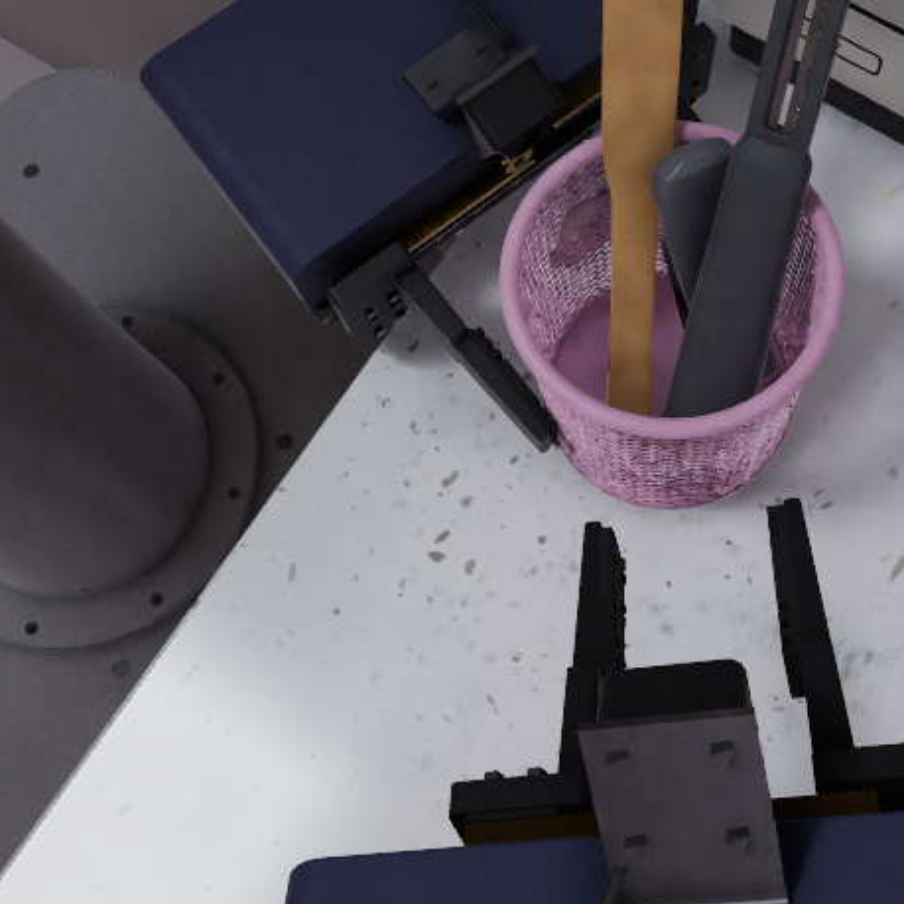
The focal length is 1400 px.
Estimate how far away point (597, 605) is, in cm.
28.8
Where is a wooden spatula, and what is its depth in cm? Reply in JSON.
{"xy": [652, 58], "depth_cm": 35.2}
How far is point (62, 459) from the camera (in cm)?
79.8
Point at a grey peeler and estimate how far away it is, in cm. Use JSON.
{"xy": [765, 221], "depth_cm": 35.2}
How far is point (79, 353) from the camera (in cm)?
78.9
